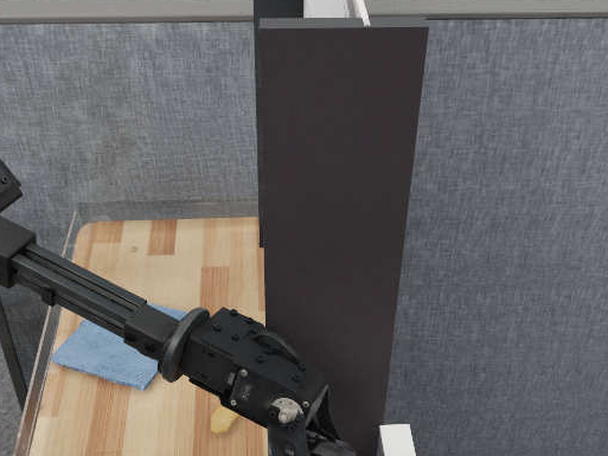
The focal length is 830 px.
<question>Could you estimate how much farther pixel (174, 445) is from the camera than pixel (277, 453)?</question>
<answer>24.3cm</answer>
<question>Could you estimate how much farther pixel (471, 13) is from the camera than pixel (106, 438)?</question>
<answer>16.5cm</answer>
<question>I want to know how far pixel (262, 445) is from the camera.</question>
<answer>72.1cm</answer>
